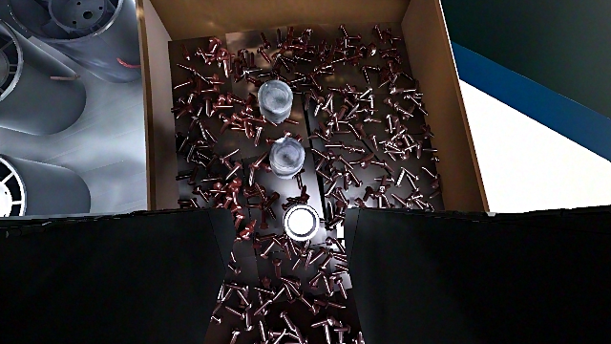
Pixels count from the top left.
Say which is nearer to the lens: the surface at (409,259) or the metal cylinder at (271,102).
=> The surface at (409,259).
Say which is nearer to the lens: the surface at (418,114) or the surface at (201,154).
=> The surface at (201,154).
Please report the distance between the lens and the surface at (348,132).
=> 5.9 inches.
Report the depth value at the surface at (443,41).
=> 5.4 inches.
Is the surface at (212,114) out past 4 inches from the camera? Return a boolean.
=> True
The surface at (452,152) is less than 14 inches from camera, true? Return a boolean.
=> True
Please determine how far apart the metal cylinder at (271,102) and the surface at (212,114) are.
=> 1.5 inches.
